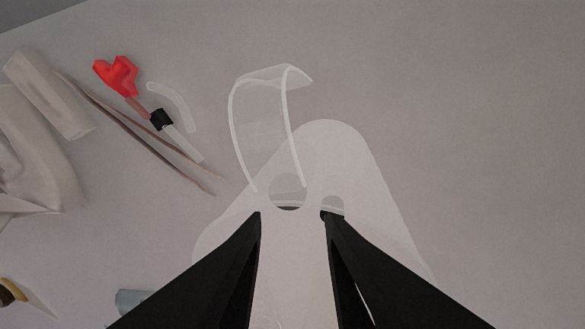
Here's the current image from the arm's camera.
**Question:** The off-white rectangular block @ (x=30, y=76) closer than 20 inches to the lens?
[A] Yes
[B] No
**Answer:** A

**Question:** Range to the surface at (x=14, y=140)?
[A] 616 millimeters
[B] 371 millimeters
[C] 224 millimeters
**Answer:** C

